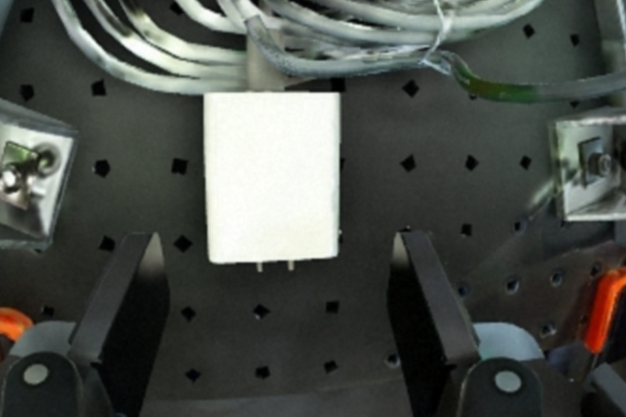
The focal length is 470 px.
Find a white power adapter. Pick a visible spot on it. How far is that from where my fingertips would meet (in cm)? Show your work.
Where the fingertips would meet: pixel (277, 261), depth ≈ 10.5 cm
White power adapter: pixel (257, 159), depth ≈ 12.6 cm
Ahead = object depth - fingertip depth = 12.6 - 10.5 = 2.1 cm
Right of the fingertips ≈ -0.6 cm
Down from the fingertips ≈ -2.4 cm
Distance = √(ahead² + right² + down²) = √(2.1² + (-0.6)² + (-2.4)²) = 3.2 cm
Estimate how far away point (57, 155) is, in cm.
12.9
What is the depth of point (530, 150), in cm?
16.2
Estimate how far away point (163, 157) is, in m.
0.141
